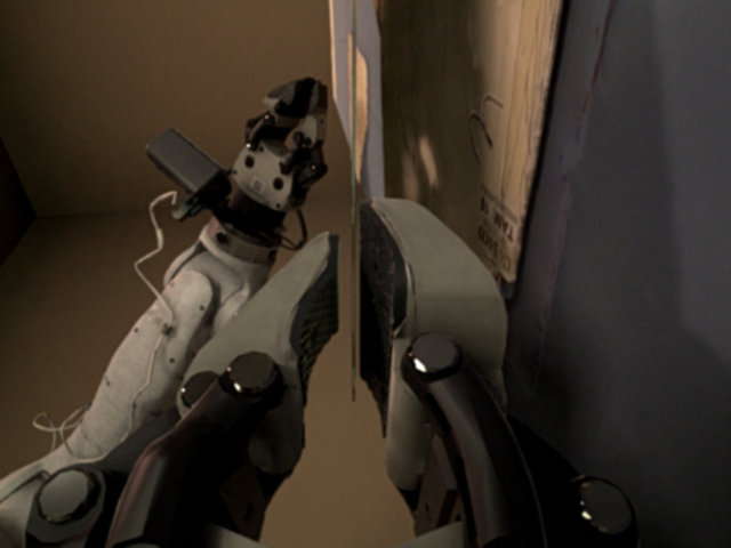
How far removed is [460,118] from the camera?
18.8cm

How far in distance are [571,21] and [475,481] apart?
0.344 ft

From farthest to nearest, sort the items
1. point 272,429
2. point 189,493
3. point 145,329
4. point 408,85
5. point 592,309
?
point 145,329, point 408,85, point 592,309, point 272,429, point 189,493

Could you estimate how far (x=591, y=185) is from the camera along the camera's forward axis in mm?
115

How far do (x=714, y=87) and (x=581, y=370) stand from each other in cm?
7.1

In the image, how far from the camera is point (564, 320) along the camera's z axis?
0.437ft

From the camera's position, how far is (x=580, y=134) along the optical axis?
0.12 metres

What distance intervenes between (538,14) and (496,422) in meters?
0.10

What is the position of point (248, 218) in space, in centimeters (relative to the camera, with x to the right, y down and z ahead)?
(-11.5, -5.5, 50.1)

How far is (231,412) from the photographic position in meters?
0.08

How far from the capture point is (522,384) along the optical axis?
6.47 inches

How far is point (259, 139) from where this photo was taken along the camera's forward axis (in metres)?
0.48

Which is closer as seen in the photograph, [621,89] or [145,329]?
[621,89]

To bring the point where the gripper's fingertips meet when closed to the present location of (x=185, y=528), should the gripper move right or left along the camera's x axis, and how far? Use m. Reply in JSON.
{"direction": "left", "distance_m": 0.018}

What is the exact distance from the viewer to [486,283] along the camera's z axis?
86 millimetres

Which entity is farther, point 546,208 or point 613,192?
point 546,208

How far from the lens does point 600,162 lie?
4.38 inches

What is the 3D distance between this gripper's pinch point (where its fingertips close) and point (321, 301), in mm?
28

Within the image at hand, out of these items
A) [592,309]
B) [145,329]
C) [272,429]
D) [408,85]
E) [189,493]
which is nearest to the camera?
[189,493]

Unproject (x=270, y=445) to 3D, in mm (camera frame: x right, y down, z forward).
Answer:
(-17, 31, 93)

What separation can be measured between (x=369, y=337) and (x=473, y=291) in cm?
4.1

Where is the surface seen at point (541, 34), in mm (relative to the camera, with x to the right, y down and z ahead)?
(43, -58, 124)

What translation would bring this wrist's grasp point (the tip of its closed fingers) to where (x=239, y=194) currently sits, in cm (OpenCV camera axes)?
(-12.0, -6.9, 36.8)

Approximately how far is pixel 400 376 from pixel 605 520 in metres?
0.04

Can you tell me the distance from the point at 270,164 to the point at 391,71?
0.728 feet

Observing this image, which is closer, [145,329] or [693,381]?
[693,381]

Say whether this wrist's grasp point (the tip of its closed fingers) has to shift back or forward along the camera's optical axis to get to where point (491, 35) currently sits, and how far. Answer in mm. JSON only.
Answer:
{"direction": "forward", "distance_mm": 21}
